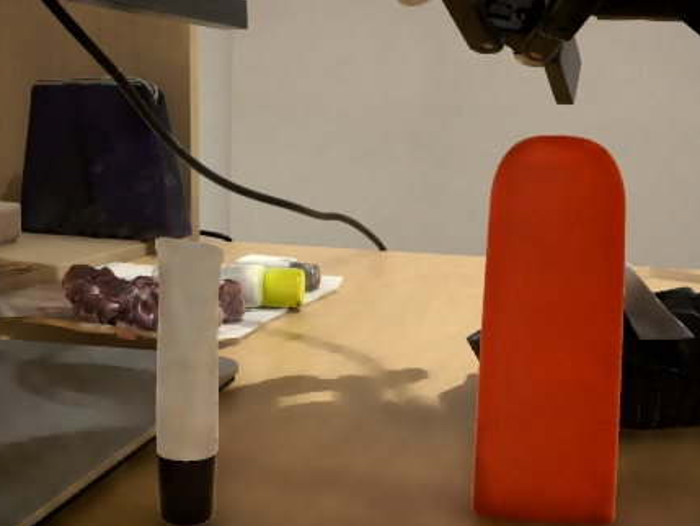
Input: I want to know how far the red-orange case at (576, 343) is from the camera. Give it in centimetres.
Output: 35.3 centimetres.
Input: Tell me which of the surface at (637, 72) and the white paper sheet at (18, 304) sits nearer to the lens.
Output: The white paper sheet at (18, 304).
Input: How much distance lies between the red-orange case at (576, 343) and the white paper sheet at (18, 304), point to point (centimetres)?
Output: 41.3 centimetres.
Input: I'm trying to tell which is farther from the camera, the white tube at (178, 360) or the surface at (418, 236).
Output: The surface at (418, 236).
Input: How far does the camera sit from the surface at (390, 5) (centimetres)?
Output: 170.3 centimetres.
